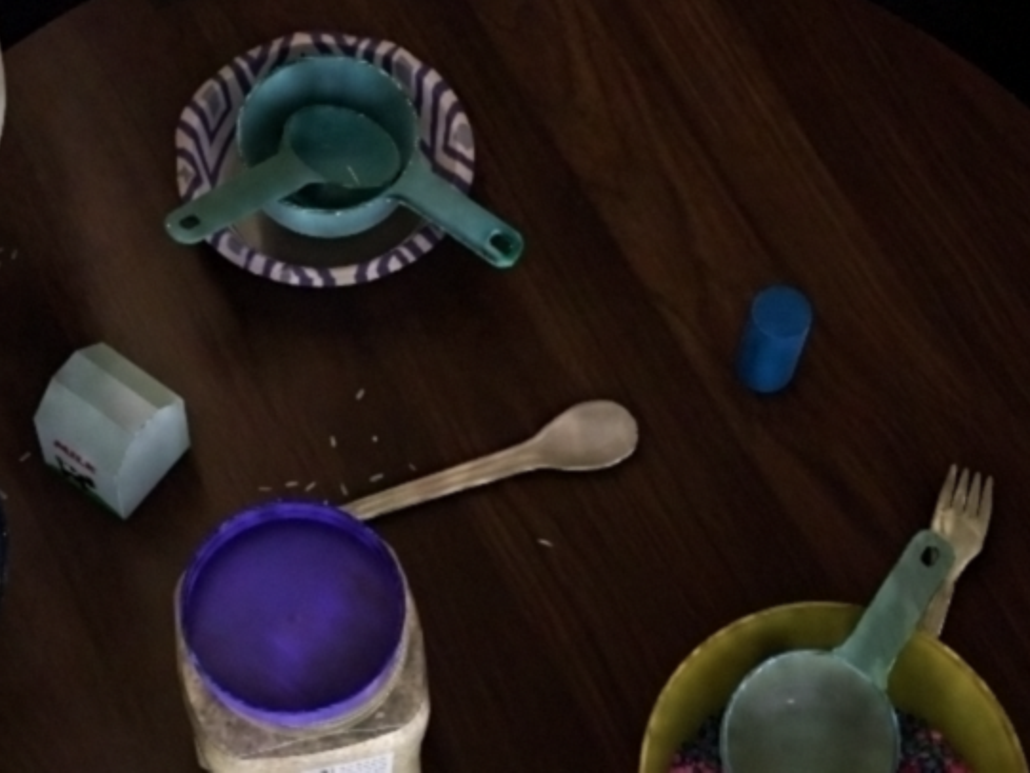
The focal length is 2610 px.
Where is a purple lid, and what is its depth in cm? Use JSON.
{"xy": [311, 572], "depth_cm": 109.0}
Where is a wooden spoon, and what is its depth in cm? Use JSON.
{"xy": [551, 448], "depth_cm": 128.3}
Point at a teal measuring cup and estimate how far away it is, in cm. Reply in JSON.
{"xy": [349, 157], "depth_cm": 134.5}
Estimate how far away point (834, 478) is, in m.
1.285
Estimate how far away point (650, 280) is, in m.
1.331
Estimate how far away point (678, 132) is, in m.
1.371
